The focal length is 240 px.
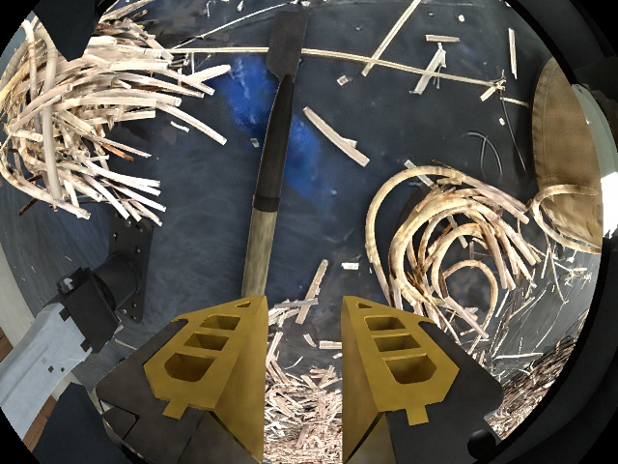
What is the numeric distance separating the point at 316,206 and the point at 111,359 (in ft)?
2.120

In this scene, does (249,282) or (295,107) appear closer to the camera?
(295,107)

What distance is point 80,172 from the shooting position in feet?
0.587

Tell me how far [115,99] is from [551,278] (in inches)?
25.51

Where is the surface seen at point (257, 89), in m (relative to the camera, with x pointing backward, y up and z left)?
(-0.219, 0.147, 0.053)

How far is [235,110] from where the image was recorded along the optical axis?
0.228m

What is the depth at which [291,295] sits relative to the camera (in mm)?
305

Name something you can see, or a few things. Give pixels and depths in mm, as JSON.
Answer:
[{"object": "curved rattan strip", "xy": [482, 208], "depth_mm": 205}, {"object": "wooden handled knife", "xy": [255, 278], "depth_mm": 263}]

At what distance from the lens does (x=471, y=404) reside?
0.096 feet

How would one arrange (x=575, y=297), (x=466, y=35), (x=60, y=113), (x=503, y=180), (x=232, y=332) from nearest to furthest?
(x=232, y=332)
(x=60, y=113)
(x=466, y=35)
(x=503, y=180)
(x=575, y=297)

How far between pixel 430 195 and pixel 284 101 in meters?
0.169

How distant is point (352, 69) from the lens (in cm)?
20.7

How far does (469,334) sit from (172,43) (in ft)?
1.968

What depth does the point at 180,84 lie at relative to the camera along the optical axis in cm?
18.7

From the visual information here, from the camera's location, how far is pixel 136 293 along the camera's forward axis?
299 millimetres

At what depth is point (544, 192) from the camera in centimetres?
19.8

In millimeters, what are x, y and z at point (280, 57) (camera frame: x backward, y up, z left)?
(-199, 173, 28)

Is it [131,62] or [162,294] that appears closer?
[131,62]
